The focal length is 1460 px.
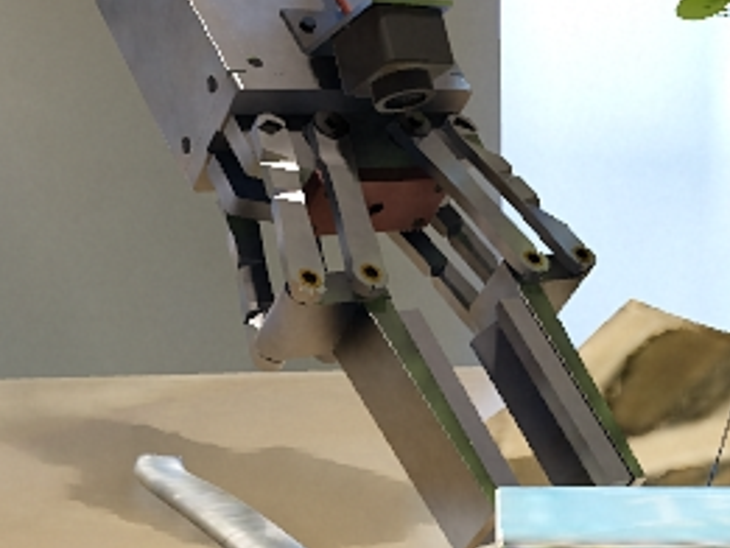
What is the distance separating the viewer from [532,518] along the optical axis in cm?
27.5

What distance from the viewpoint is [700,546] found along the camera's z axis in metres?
0.256

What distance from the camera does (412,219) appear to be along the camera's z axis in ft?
1.404

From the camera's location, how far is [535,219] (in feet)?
1.366

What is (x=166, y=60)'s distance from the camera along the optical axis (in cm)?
42.5

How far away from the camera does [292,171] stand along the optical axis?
38.6 cm

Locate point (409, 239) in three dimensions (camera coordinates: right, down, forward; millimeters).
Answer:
(13, -10, 431)

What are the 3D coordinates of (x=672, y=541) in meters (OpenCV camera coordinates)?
(0.055, 0.048, 0.258)

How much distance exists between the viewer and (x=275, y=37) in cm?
41.6

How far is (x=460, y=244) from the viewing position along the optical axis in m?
0.440

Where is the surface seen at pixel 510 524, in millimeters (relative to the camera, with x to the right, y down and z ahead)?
(27, 47, 272)

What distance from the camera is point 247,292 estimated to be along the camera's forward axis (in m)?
0.389
